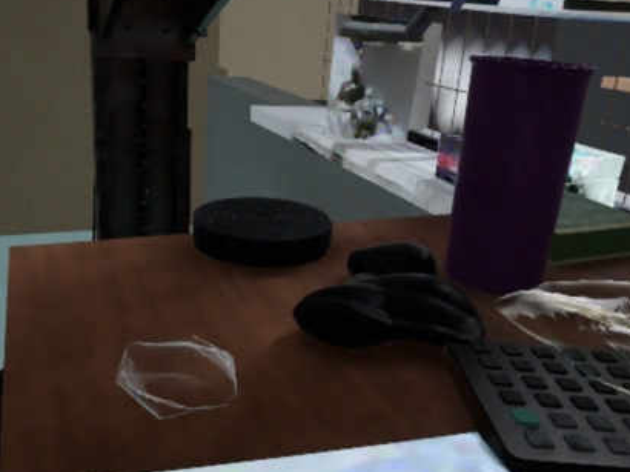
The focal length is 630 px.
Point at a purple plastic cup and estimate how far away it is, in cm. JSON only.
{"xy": [540, 142], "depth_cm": 43.8}
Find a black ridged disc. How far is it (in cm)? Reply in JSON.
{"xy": [232, 219], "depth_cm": 52.3}
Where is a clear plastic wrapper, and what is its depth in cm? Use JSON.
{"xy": [166, 365], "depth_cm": 31.9}
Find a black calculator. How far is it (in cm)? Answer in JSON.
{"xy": [566, 448], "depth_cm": 28.4}
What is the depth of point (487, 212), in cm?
46.2
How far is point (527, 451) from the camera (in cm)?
27.9
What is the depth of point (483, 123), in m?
0.451
